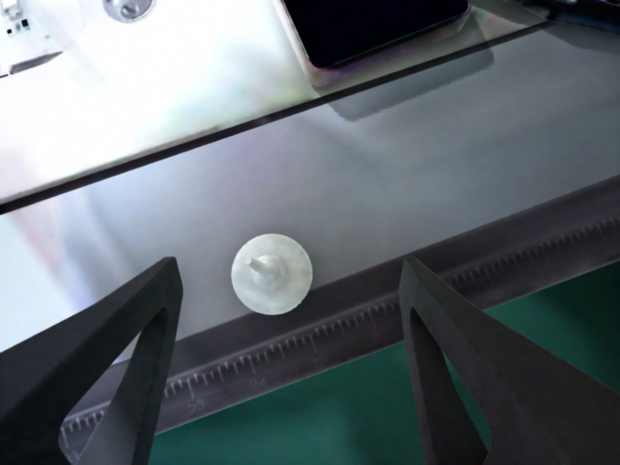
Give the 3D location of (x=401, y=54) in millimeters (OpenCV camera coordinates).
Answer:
(39, -77, 186)

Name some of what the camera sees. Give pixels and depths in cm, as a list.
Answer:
- pale bottle-shaped container [250, 292]: 12.3 cm

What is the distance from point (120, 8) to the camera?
0.623ft

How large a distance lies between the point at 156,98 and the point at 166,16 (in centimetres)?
3.9

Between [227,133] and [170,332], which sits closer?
[170,332]

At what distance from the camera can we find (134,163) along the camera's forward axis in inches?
7.15

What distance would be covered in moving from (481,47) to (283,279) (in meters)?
0.145

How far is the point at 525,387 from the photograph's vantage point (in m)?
0.064

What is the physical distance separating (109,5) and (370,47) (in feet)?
0.385

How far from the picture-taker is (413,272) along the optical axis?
0.113m

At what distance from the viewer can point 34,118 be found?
0.184m

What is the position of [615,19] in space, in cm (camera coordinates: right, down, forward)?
(12.9, -9.0, 18.1)

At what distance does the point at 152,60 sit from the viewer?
0.617ft

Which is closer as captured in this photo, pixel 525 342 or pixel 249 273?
pixel 525 342

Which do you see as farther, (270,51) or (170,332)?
(270,51)

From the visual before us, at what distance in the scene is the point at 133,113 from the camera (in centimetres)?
18.5

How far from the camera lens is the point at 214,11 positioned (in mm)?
192

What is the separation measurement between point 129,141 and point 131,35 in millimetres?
49
